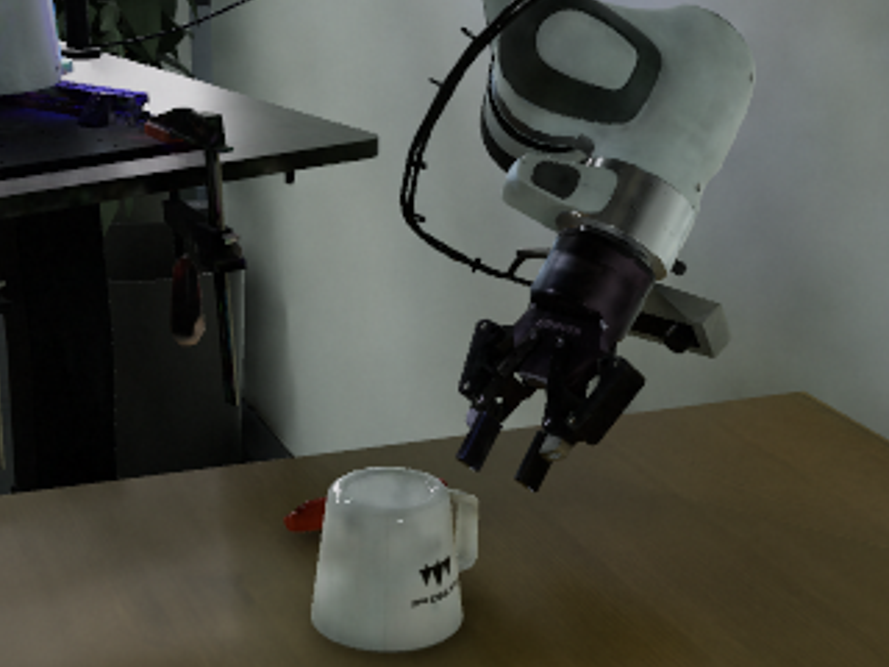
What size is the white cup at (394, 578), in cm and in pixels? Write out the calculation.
Actual span ~ 11.7 cm
Endpoints: (384, 652), (410, 469)
Apparent span = sqrt((410 - 384)**2 + (652 - 469)**2) = 185 px
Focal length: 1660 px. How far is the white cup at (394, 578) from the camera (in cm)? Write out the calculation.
Depth = focal length * actual span / apparent span = 1660 * 11.7 / 185 = 105.0 cm
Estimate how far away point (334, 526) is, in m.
1.00
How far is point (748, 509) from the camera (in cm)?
122.8
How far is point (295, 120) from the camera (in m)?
1.52
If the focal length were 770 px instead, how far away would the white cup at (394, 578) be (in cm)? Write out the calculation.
Depth = focal length * actual span / apparent span = 770 * 11.7 / 185 = 48.7 cm
